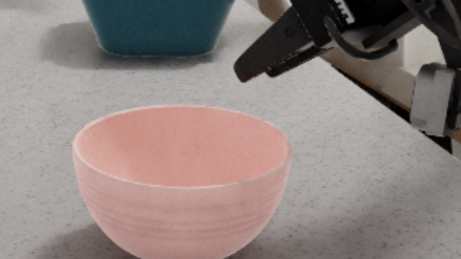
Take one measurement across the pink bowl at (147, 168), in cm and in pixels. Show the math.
Actual span ≈ 13.2 cm
Edges: (78, 186), (285, 186)
Apparent span = 285 - 78 = 207 px
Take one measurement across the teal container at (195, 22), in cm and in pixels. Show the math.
Actual span ≈ 17.5 cm
Edges: (82, 4), (232, 4)
Apparent span = 232 - 82 = 150 px
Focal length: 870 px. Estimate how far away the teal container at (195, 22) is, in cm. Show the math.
Distance = focal length · actual span / apparent span = 870 · 17.5 / 150 = 101.5 cm
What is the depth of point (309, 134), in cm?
81.2
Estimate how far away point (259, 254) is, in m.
0.605
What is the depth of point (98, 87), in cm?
92.7
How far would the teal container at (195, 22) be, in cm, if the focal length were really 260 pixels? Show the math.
Distance = focal length · actual span / apparent span = 260 · 17.5 / 150 = 30.3 cm
